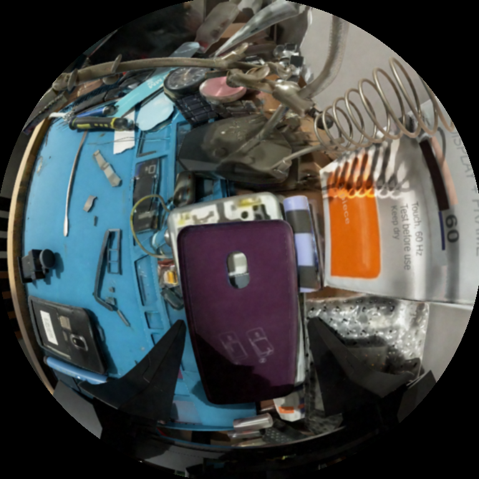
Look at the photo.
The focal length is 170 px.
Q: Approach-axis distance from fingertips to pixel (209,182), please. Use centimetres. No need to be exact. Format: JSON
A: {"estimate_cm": 6}
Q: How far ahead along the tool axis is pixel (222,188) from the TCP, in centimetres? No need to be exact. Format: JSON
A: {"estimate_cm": 6}
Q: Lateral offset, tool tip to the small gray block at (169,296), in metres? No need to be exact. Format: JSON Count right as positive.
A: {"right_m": -0.06}
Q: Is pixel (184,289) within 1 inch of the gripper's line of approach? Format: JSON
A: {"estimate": false}
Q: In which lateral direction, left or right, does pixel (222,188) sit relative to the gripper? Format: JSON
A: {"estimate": "left"}
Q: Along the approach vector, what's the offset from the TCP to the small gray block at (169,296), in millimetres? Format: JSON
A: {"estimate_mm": 15}
